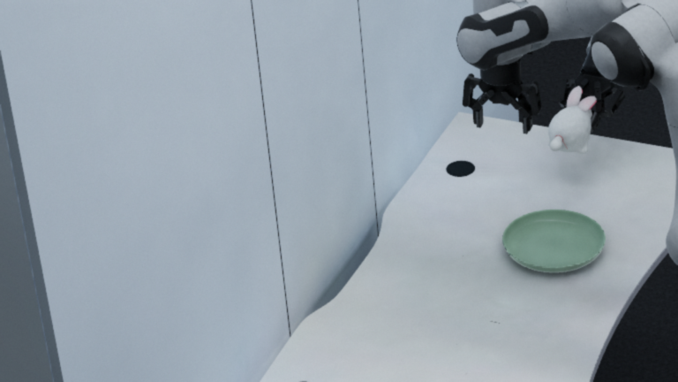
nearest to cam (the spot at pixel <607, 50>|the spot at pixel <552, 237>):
the spot at pixel <607, 50>
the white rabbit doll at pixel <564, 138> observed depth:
4.40 m
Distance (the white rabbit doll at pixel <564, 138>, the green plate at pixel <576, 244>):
0.22 m
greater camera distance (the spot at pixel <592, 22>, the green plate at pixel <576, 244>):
the green plate at pixel <576, 244>
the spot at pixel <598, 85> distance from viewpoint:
4.47 m
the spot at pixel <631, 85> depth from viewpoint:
3.55 m
